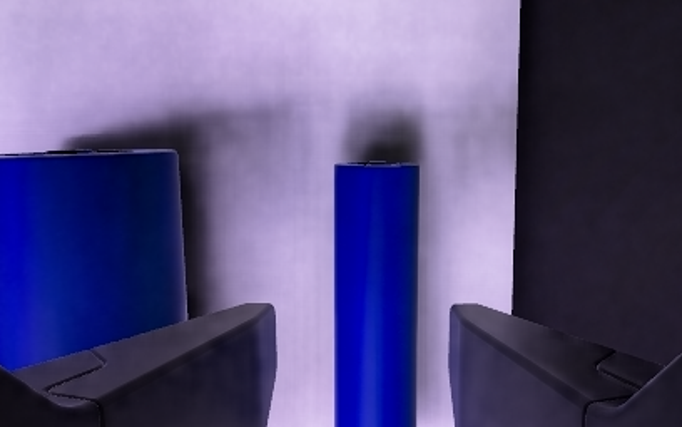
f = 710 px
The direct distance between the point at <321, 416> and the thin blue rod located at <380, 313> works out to 3cm.
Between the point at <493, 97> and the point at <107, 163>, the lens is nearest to the point at <107, 163>.
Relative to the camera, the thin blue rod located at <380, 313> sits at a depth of 12cm.
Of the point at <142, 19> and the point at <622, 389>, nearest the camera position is the point at <622, 389>.
